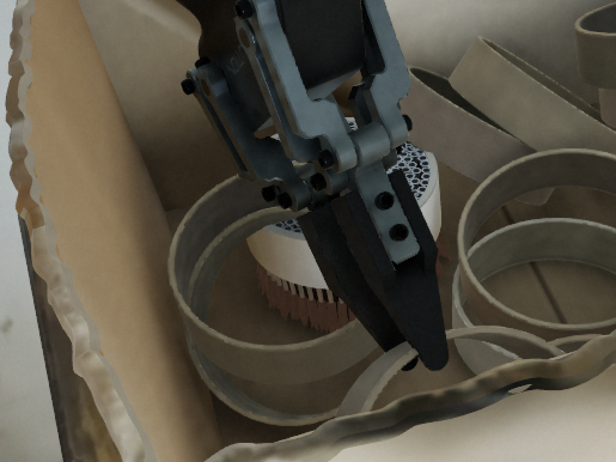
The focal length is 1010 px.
* **extra depth of the ring seen at column 492, row 254 over the spot at column 328, row 281:** 14 cm
* **viewer distance to the spot at column 113, row 174:** 41 cm
* **the spot at column 115, row 71 or the spot at column 37, row 47 in front:** the spot at column 37, row 47
